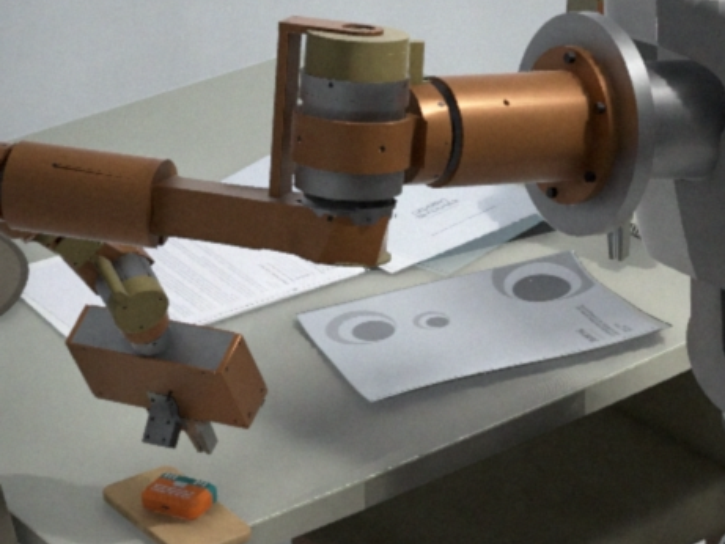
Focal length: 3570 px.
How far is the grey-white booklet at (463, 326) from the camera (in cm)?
364.3
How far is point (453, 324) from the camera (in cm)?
347.7
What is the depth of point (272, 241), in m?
2.549
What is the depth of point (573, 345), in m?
3.418
